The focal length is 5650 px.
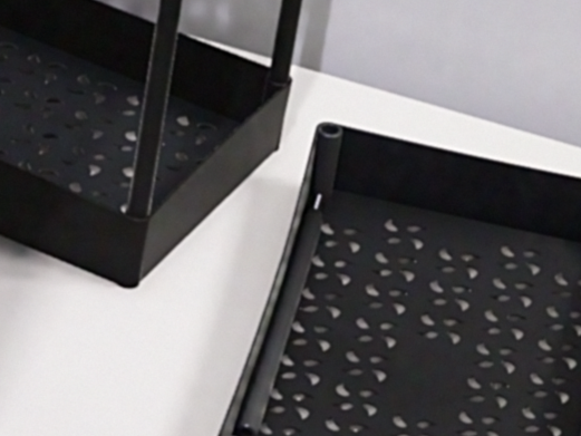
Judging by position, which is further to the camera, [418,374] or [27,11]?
[27,11]

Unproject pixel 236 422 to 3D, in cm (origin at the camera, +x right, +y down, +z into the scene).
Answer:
(-2.9, 11.2, 309.7)

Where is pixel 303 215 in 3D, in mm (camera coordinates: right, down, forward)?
(8, -1, 3255)

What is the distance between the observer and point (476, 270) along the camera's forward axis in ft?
10.67

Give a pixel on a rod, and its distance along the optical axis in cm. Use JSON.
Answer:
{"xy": [262, 393], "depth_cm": 310.3}

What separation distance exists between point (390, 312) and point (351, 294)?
0.085 feet

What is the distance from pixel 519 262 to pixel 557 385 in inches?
4.64

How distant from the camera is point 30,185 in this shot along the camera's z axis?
3191mm

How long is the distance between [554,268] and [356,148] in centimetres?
13.5

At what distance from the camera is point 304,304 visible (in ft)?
10.49

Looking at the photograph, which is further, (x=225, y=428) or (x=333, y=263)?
(x=333, y=263)

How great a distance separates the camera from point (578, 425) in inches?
123.62

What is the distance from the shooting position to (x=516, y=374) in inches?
124.88

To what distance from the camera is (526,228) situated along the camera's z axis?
10.792 ft

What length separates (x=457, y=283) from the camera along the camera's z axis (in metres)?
3.24

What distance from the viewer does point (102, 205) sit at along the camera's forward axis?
3173 mm

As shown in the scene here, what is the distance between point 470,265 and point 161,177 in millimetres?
188
